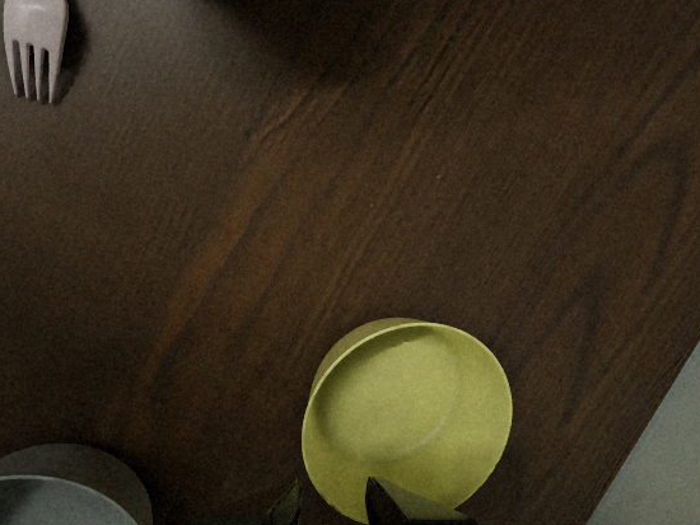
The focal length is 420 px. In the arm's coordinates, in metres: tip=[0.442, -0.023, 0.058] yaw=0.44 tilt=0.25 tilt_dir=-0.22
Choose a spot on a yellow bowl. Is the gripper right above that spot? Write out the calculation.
Yellow bowl: at (363, 401)
Going straight down, the gripper lands at: (314, 410)
Gap right in the image ≈ 0.033 m
Gap up in the image ≈ -0.001 m
Image right, in the arm's axes = (cos(yaw), sin(yaw)) = (cos(0.44), sin(0.44)) = (0.905, 0.426)
Image up, in the arm's axes = (-sin(yaw), cos(yaw)) = (-0.426, 0.905)
Move = gap right × image right + gap up × image up = 0.033 × (0.905, 0.426) + (-0.001) × (-0.426, 0.905) = (0.030, 0.013) m
Goal = tip + move = (0.442, -0.023) + (0.030, 0.013) = (0.472, -0.010) m
Length of the move = √(0.030² + 0.013²) = 0.033 m
Lined up (within 0.02 m)? 0.033 ≥ 0.02, so no
